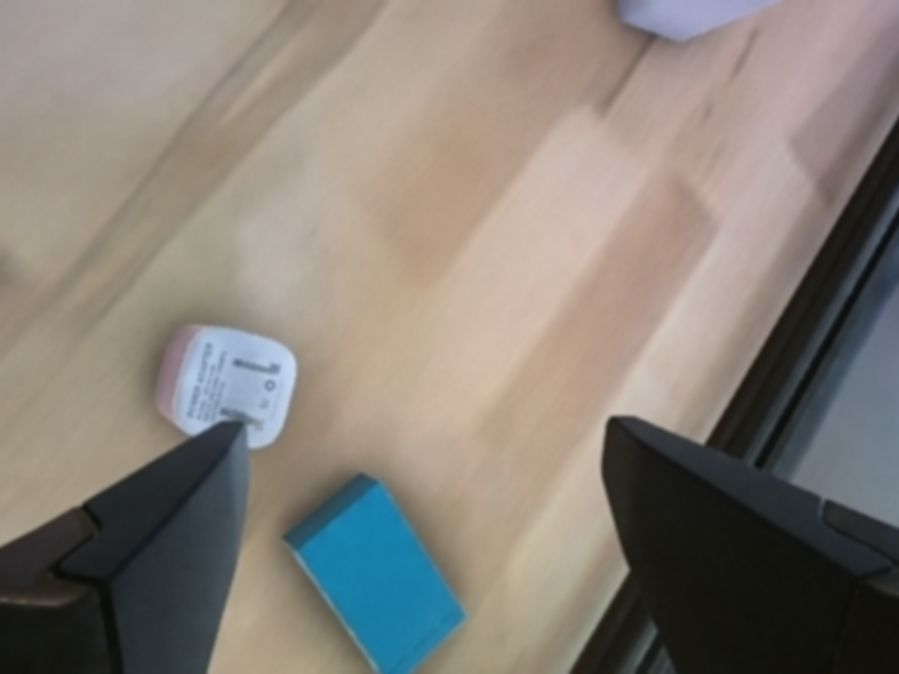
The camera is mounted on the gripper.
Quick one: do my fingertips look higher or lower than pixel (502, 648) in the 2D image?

Higher.

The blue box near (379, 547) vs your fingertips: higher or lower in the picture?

Lower.

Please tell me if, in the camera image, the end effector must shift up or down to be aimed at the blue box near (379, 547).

Down.

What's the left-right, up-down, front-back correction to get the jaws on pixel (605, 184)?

8.3 cm right, 1.6 cm up, 18.0 cm forward.

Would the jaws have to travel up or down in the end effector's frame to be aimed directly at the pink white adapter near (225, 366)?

Down.

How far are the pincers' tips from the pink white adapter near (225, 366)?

8.2 cm.

